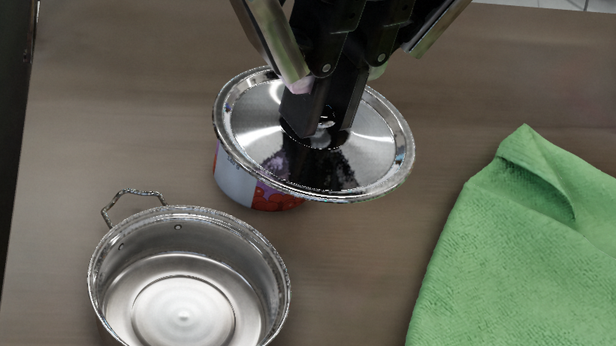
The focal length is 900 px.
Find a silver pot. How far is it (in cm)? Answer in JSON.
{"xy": [216, 273], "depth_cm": 48.0}
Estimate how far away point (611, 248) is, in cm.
53.6
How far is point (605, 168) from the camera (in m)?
0.600
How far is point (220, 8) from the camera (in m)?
0.679
